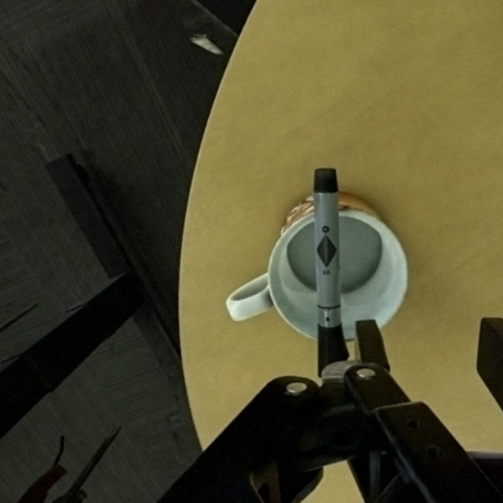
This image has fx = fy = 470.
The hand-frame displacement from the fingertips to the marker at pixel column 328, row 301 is 33 millimetres to the left, 29 millimetres down and 124 millimetres forward.
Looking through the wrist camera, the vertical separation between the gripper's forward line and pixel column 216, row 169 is 43 millimetres up.
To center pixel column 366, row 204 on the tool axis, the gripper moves 1 millimetre to the left and 17 millimetres up.
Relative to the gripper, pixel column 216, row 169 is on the left.
